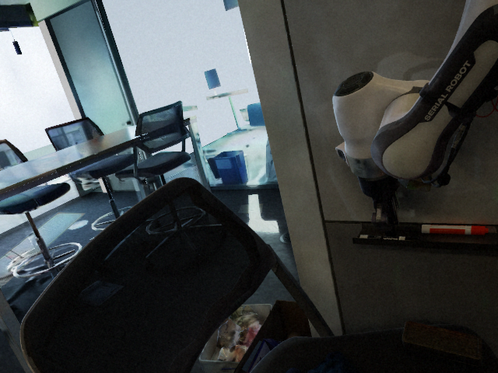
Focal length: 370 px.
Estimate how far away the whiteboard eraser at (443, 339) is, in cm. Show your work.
Actual size ~ 5.2 cm
Edges: (439, 357), (446, 329)
Size in the image = sqrt((446 - 439)**2 + (357 - 329)**2) = 29 px
Depth = focal length * actual size / size in the image = 370 * 5.2 / 29 = 66.3 cm
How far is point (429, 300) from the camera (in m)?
0.89
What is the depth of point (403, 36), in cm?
70.5
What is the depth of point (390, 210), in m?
0.74
